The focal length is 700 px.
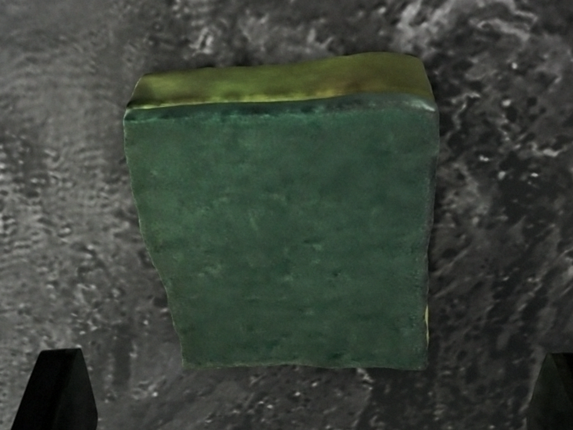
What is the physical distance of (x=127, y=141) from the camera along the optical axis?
6.05 inches

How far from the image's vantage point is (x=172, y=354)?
0.220 m

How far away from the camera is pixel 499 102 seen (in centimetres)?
16.8

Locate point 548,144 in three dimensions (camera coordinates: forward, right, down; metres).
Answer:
(0.175, 0.065, -0.018)

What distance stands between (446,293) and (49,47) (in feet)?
0.412

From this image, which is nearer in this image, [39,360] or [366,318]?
[39,360]

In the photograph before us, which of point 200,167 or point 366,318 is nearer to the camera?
point 200,167

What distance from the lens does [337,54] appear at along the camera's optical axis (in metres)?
0.161

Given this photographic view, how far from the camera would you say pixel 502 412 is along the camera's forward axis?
0.772 feet

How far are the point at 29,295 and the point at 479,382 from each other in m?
0.143

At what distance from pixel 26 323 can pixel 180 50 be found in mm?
103

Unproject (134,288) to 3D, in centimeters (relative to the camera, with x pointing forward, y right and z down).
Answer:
(20.4, -4.4, 2.1)

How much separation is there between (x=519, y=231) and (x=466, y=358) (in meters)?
0.051

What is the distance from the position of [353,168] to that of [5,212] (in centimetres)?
9.7

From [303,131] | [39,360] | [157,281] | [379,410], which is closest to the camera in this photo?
[39,360]

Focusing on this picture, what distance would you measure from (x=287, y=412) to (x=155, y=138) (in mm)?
122

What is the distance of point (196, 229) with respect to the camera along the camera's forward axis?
0.168m

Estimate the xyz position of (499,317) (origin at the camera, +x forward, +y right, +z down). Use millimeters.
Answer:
(210, 64, 31)

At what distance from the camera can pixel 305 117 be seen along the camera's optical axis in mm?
146

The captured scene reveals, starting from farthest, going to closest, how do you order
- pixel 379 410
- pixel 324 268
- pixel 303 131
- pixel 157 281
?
1. pixel 379 410
2. pixel 157 281
3. pixel 324 268
4. pixel 303 131

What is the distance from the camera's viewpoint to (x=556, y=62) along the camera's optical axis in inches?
6.39

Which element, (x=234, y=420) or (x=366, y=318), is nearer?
(x=366, y=318)

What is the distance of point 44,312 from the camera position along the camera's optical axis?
210mm
